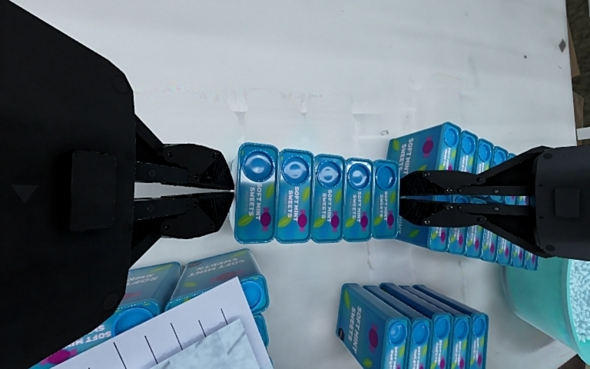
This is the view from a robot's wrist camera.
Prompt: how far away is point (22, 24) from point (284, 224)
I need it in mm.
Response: 166

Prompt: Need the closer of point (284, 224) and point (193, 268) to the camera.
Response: point (284, 224)

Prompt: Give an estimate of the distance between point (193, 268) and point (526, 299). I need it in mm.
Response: 617

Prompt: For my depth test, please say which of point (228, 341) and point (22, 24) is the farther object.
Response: point (228, 341)

